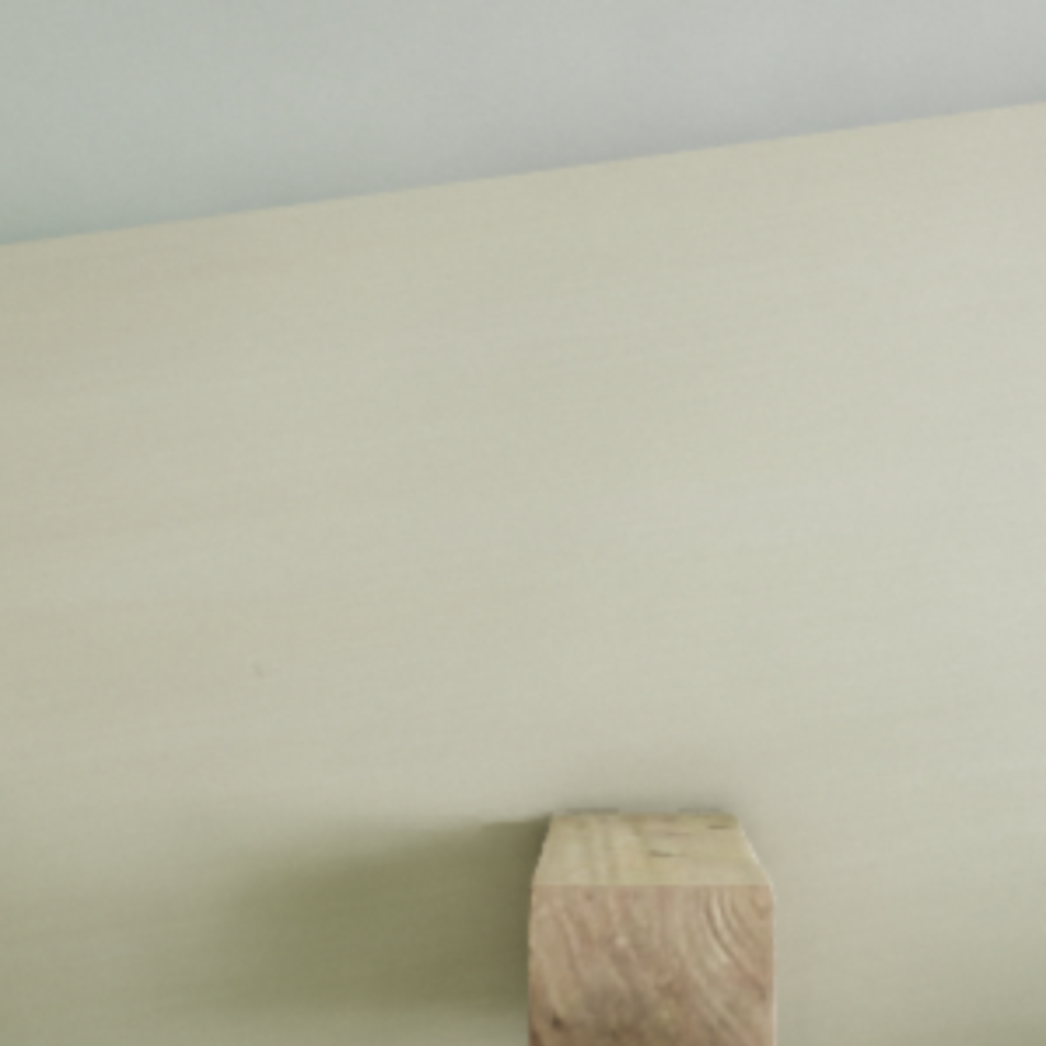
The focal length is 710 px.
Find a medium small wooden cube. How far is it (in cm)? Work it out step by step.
Position in the image: (603, 963)
Opposite edges: (529, 984), (775, 984)
Size in the image = 775 - 529 = 246 px
Real size ≈ 4.9 cm
Distance = focal length × real size / size in the image = 710 × 4.9 / 246 = 14.1 cm
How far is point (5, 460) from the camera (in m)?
0.206
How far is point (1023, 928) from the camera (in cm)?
19.0
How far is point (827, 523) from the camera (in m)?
0.204
